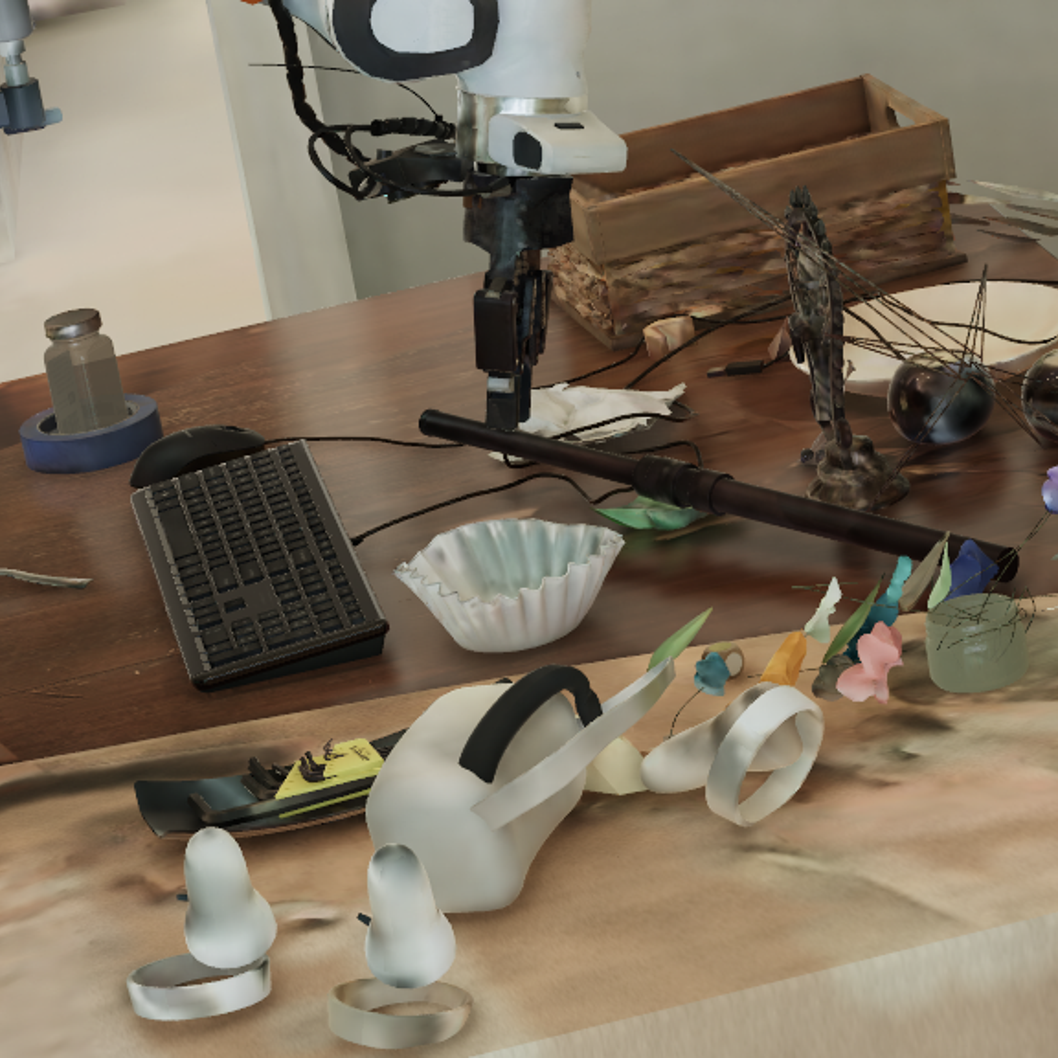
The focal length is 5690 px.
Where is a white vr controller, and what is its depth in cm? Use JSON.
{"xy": [217, 902], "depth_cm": 330.4}
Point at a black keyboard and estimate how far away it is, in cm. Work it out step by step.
Position in the image: (241, 551)
Edges: (163, 600), (363, 539)
Size in pixels = sqrt((363 - 163)^2 + (600 - 539)^2) = 209 px
Physical size: about 15.6 cm
Distance from the camera = focal length * physical size / size in pixels = 5690 * 15.6 / 209 = 424.7 cm
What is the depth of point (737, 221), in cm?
444.3
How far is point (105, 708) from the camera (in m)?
3.882
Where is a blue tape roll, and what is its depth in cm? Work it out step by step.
Position in the image: (125, 434)
Edges: (24, 448), (161, 422)
Size in pixels = sqrt((161 - 24)^2 + (448 - 422)^2) = 139 px
Physical size: about 10.8 cm
Distance from the camera = focal length * physical size / size in pixels = 5690 * 10.8 / 139 = 442.1 cm
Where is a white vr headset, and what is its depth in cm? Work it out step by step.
Position in the image: (469, 807)
Edges: (437, 698), (578, 799)
Size in pixels = sqrt((578 - 437)^2 + (799 - 698)^2) = 173 px
Physical size: about 10.7 cm
Distance from the camera = focal length * physical size / size in pixels = 5690 * 10.7 / 173 = 351.9 cm
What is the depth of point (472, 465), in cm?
424.0
